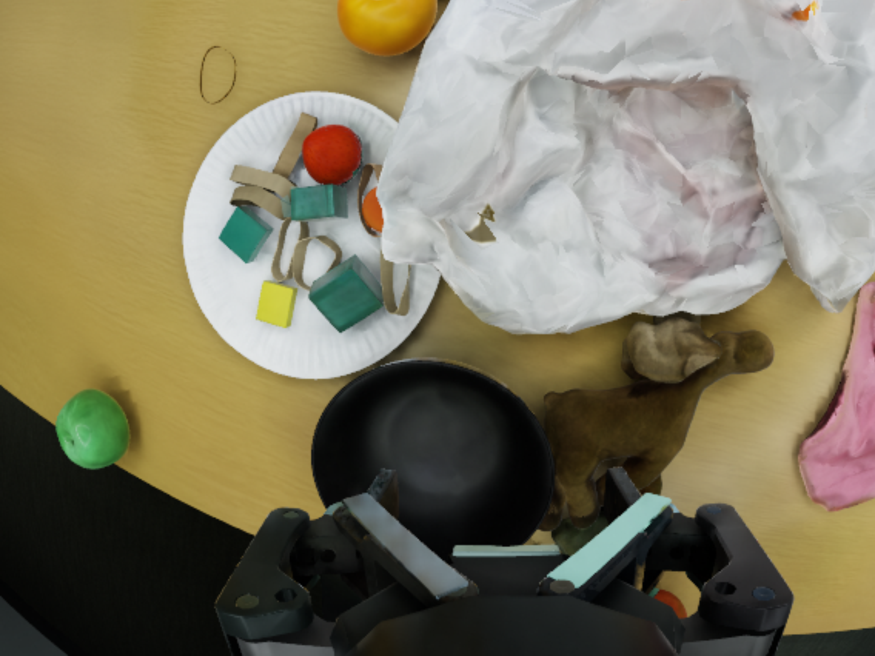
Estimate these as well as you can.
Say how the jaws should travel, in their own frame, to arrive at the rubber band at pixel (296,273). The fingertips will meet the rubber band at pixel (296,273) after a gripper-frame move of 15.7 centimeters to the left, 8.8 centimeters up and 16.4 centimeters forward.
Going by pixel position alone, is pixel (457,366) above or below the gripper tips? In the picture, pixel (457,366) is above the gripper tips.
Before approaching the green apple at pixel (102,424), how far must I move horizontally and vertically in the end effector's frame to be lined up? The in-plane displacement from the gripper axis to the green apple at pixel (102,424) amounts to 36.6 centimeters to the left and 4.9 centimeters down.
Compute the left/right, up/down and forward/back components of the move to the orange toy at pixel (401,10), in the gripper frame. Move 6.7 centimeters to the left, 27.2 centimeters up and 10.9 centimeters forward.
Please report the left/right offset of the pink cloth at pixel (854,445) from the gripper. Something like 32.6 centimeters to the right.
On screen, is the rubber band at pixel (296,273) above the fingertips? Yes.
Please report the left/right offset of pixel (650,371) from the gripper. Something like 10.7 centimeters to the right.
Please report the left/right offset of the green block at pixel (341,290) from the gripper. Something like 11.0 centimeters to the left.
